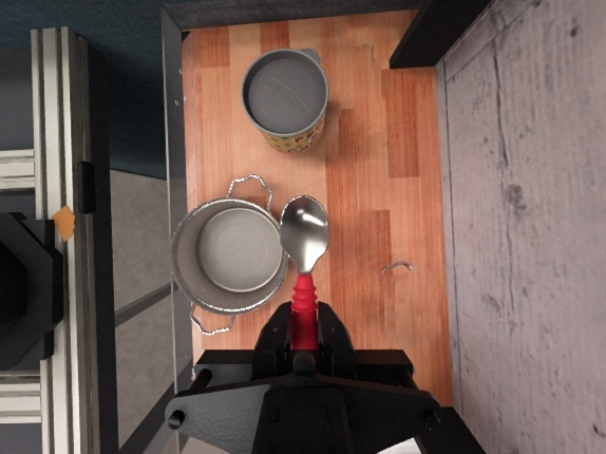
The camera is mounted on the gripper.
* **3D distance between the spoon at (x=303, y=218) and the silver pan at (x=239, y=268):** 12 centimeters.
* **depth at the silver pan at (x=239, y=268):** 22 centimeters.
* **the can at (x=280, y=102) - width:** 7 centimeters.
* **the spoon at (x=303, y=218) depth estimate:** 15 centimeters.
